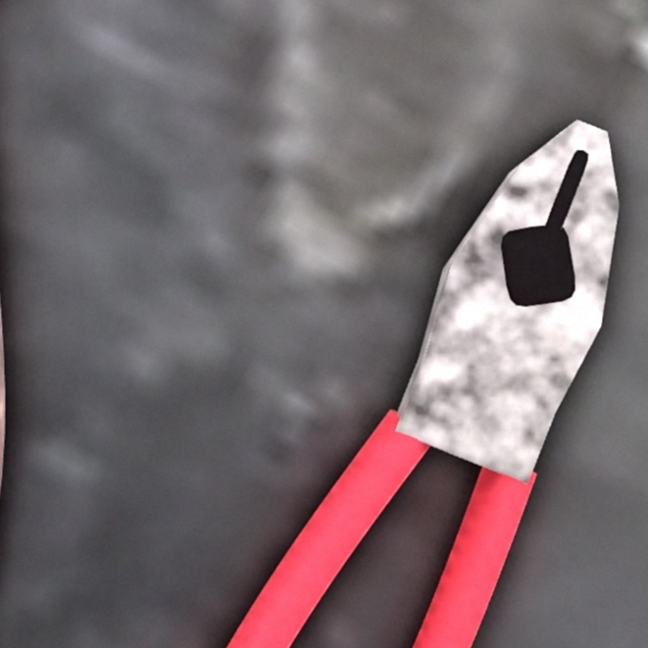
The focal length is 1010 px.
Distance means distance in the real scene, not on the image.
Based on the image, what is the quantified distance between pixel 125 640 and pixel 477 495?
7.4cm

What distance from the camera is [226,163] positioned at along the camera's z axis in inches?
7.73

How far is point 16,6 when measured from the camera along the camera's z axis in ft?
0.64

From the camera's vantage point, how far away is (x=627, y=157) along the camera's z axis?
0.20 m

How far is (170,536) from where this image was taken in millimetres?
197

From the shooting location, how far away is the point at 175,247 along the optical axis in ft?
0.64

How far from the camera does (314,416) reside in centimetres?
19.7

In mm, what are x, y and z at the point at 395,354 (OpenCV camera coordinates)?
(14, 6, 197)

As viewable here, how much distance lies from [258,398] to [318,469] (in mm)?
18

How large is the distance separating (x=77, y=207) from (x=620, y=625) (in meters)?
0.13

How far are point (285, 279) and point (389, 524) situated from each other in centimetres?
5.2

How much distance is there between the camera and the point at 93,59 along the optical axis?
196 millimetres

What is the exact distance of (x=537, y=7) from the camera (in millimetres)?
197

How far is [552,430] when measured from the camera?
198mm

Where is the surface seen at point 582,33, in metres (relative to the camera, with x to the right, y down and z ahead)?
(0.051, -0.057, 0.197)

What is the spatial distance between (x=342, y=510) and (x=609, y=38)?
105mm

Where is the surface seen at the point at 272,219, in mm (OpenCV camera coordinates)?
(-10, -21, 196)

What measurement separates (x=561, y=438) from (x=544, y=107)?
0.07 meters
